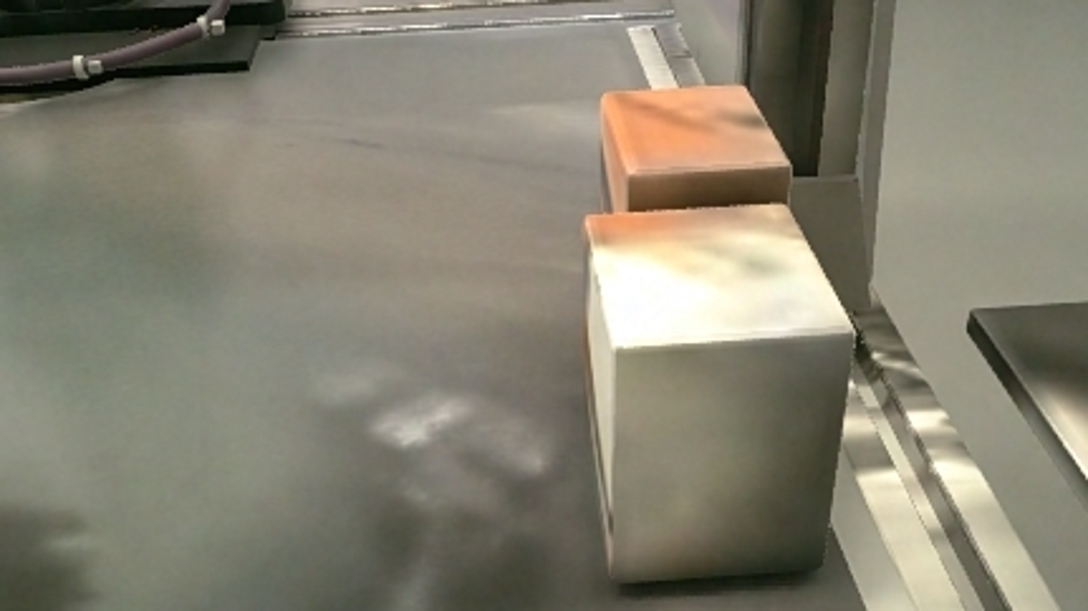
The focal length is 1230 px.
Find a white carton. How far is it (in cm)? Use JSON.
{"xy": [725, 377], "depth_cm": 22.1}
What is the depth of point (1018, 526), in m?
1.404
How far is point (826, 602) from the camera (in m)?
0.244
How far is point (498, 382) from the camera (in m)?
0.313
